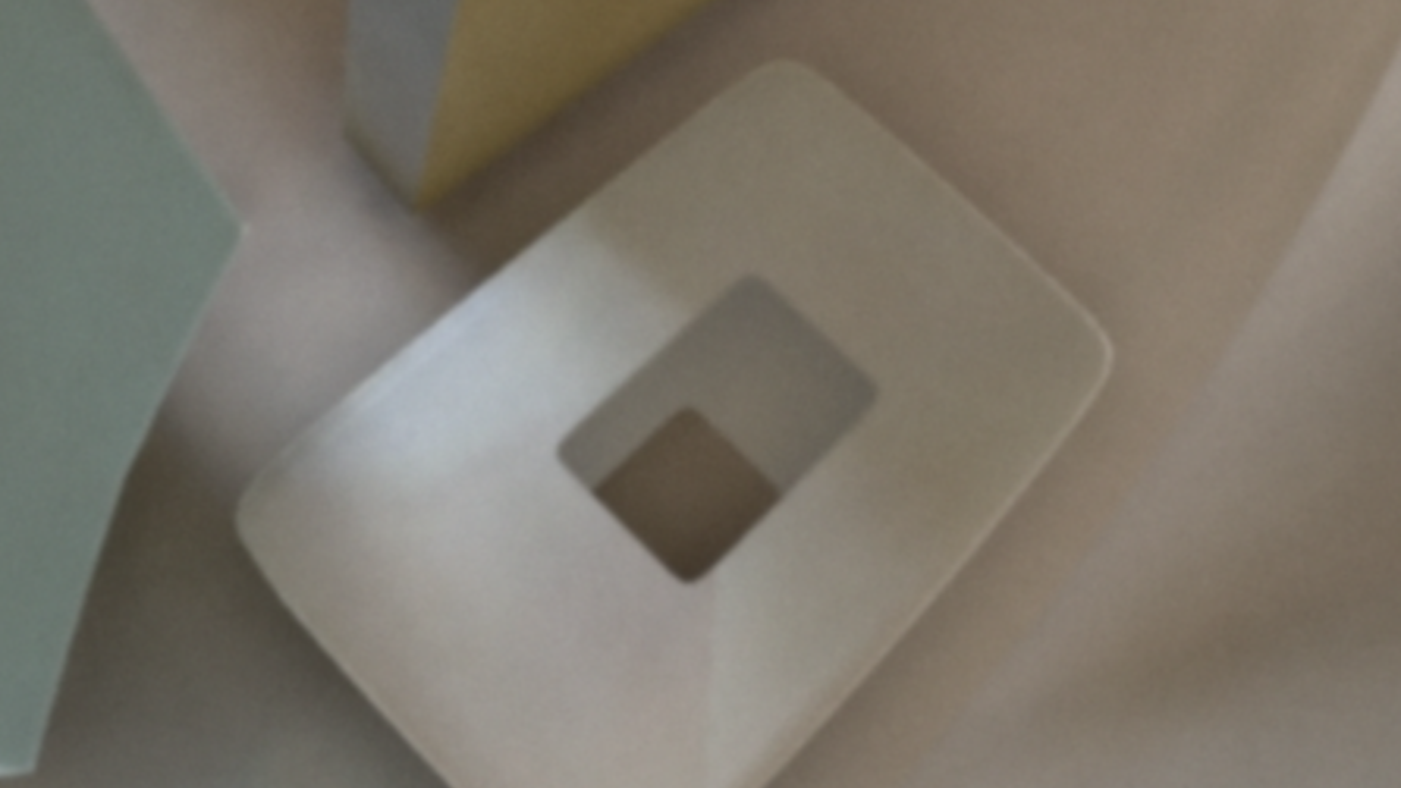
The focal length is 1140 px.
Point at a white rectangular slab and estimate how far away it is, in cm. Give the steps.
Pixel: (494, 572)
Edges: (495, 276), (879, 660)
Apparent span = √((879 − 495)² + (660 − 276)²) = 543 px
Real span ≈ 5.2 cm
Distance from the camera = focal length × real span ÷ apparent span = 1140 × 5.2 ÷ 543 = 10.9 cm
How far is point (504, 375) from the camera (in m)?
0.108
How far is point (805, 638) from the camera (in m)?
0.099
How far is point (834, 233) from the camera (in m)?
0.116
